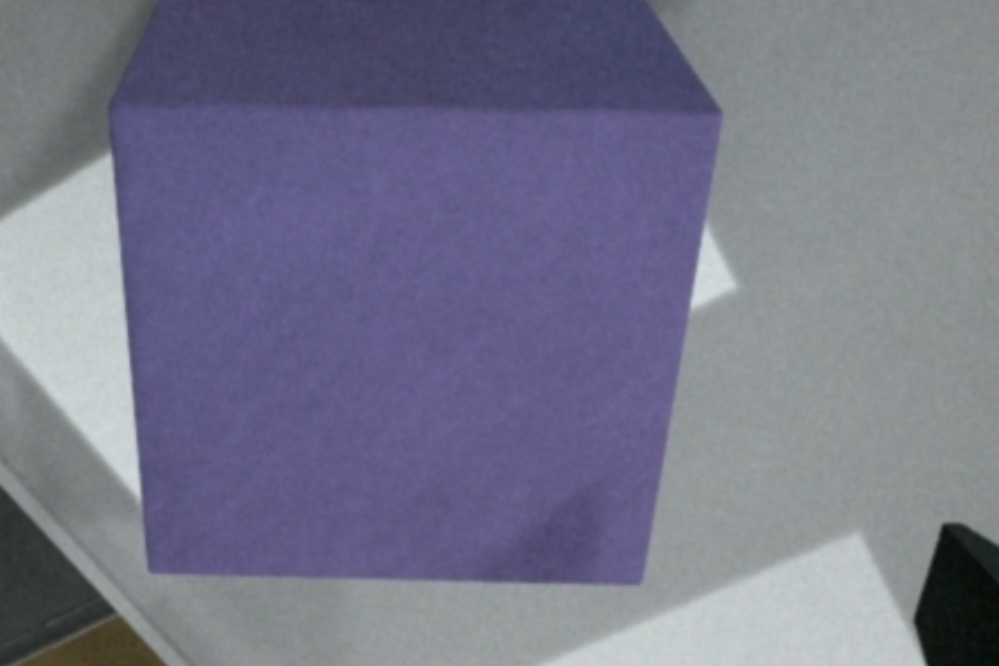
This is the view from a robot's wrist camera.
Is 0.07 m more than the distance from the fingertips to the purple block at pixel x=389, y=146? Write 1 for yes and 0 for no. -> 1
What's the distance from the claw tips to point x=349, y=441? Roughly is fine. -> approx 4 cm
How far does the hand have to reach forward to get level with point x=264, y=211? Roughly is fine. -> 4 cm ahead.
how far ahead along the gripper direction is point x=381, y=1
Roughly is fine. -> Roughly 7 cm ahead of the tips.
